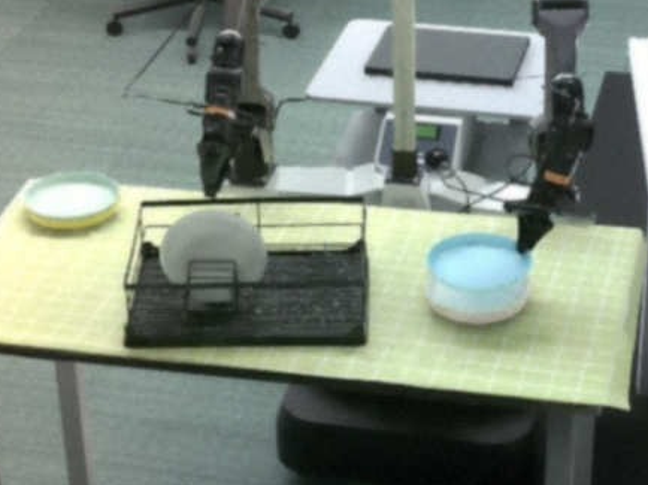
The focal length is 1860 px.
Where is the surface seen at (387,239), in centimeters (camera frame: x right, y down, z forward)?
(11.8, -0.6, 345.1)

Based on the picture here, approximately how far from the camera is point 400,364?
10.113 ft

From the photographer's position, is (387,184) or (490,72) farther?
(490,72)

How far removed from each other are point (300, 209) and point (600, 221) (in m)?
1.66

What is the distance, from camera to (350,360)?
122.03 inches

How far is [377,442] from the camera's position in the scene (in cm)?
389.1

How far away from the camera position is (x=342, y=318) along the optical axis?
319.0 centimetres

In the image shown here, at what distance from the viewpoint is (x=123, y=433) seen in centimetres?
423.1

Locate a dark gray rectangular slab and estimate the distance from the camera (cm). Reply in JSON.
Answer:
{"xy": [445, 52], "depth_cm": 398.4}

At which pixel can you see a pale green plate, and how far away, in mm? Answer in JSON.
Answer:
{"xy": [50, 202], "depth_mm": 3584}

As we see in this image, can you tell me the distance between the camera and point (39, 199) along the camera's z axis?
359.6 cm

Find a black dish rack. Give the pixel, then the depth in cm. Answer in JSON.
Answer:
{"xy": [348, 282], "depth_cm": 307.8}

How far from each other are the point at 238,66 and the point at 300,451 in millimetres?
1000

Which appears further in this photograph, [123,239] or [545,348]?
[123,239]

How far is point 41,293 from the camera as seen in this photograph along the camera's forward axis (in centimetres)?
331.7

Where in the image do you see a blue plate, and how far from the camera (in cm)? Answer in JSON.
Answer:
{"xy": [490, 251], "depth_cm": 327.6}

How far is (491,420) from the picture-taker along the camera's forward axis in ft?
12.81

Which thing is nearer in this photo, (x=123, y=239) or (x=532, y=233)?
(x=532, y=233)

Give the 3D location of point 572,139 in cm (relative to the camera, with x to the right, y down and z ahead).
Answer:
(42.2, -17.5, 315.0)

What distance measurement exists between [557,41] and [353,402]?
1076 millimetres

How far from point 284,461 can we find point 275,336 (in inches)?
36.05
